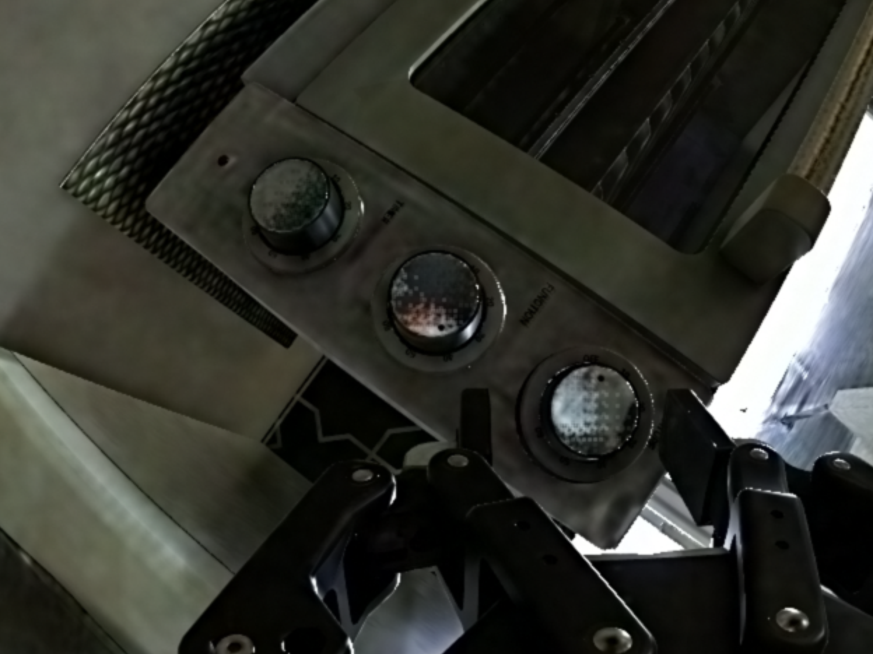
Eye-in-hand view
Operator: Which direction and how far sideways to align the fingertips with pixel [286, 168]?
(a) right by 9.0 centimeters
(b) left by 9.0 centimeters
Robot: b
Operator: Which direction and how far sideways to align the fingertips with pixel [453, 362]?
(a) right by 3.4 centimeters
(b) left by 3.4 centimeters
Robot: b
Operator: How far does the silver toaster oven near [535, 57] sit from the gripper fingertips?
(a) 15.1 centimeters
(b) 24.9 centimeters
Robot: a
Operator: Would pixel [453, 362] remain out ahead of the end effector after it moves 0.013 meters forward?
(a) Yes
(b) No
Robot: a
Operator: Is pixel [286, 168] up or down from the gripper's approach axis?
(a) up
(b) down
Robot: a
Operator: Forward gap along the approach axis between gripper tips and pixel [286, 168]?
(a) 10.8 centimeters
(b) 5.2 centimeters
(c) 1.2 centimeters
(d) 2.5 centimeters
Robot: b
